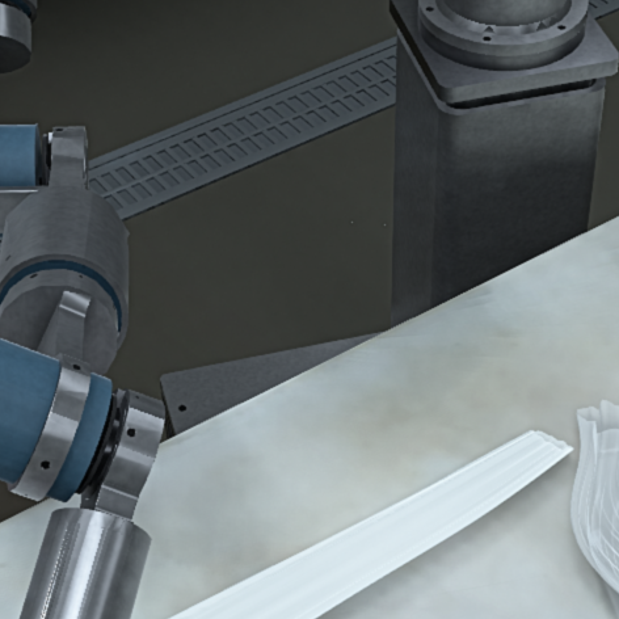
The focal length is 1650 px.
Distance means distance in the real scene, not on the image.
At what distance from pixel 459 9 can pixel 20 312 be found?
1.946 feet

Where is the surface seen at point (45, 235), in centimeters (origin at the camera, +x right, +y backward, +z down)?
(-13.7, -85.1, -3.8)

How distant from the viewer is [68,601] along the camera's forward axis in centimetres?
69.7

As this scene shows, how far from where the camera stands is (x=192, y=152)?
2.716 metres

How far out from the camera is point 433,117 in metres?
1.325

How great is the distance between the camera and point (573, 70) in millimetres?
1293

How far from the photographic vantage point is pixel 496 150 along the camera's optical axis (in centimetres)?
133.1

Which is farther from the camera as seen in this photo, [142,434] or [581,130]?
[581,130]

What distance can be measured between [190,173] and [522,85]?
143.1 cm

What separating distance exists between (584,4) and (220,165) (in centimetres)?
142.3

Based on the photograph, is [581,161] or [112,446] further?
[581,161]

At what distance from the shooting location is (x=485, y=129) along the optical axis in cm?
131.4

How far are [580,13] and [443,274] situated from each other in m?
0.250

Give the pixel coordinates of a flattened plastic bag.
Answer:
[325,565]

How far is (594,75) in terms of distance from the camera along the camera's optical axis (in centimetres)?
130.2

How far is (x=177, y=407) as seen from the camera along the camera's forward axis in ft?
6.069

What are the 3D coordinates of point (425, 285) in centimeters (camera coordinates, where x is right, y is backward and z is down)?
(10.2, -144.9, -2.1)
